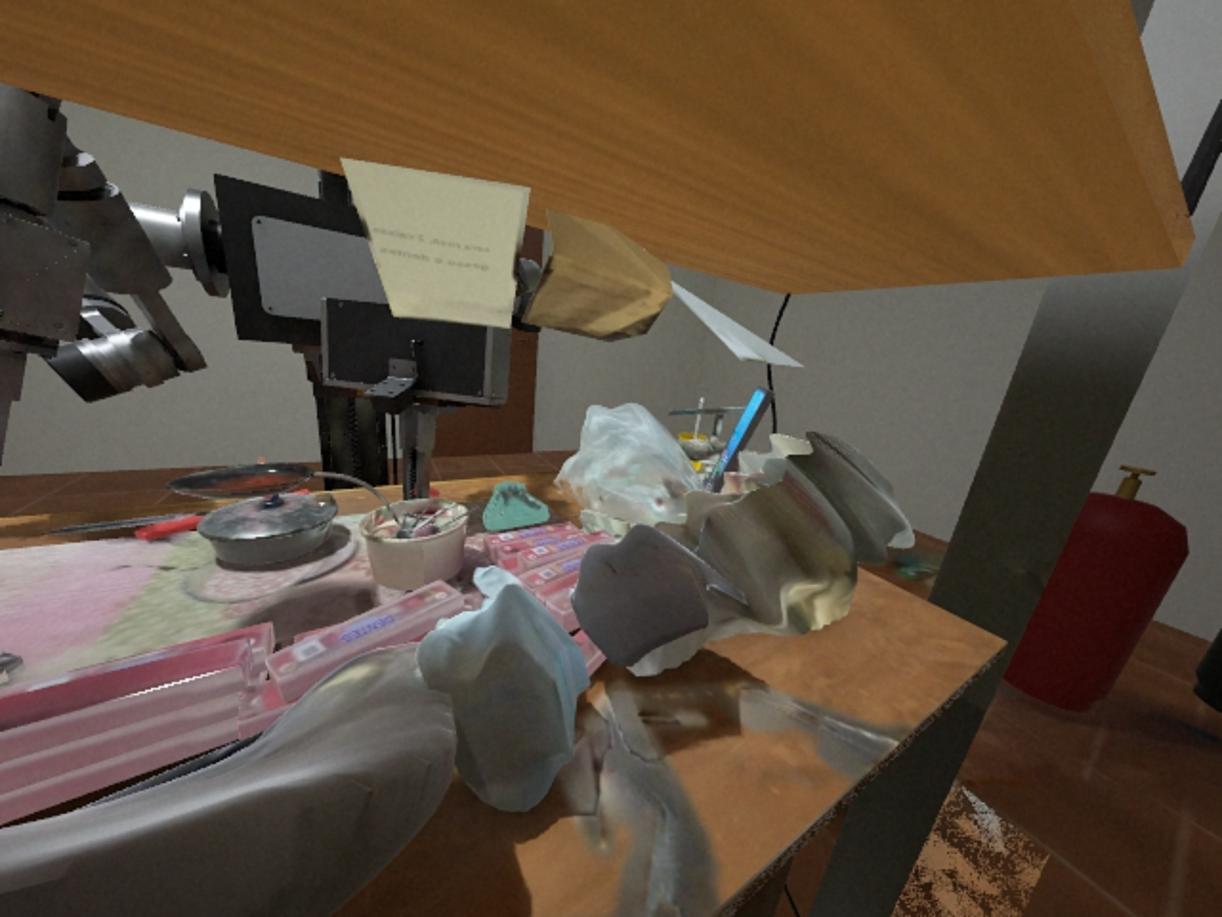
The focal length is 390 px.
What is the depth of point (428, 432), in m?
0.373
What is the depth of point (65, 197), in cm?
35.6
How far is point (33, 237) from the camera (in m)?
0.272
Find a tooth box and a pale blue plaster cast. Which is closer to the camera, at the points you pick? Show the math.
Tooth box: pixel (83, 711), depth: about 14.8 cm
Pale blue plaster cast: pixel (522, 677), depth: about 16.9 cm
Comparison: 14.8 < 16.9
Answer: tooth box
